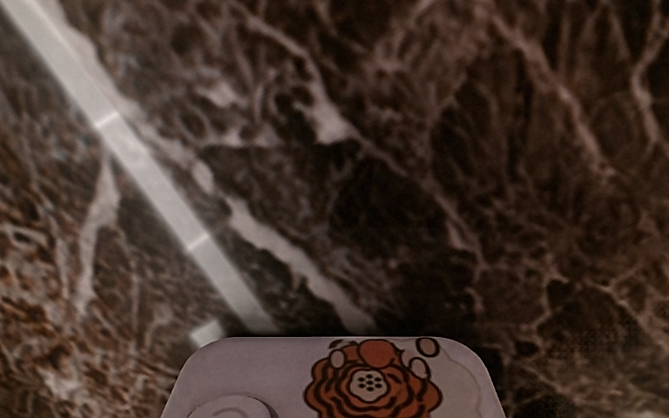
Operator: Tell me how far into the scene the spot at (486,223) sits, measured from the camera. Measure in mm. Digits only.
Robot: 103
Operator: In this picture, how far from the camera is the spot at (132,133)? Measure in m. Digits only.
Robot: 0.100
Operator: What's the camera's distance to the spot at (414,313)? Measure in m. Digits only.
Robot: 0.110
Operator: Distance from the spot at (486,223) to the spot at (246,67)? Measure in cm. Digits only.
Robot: 5.2
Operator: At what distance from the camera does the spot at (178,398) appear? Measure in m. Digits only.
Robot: 0.090
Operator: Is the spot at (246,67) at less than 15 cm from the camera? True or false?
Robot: True.
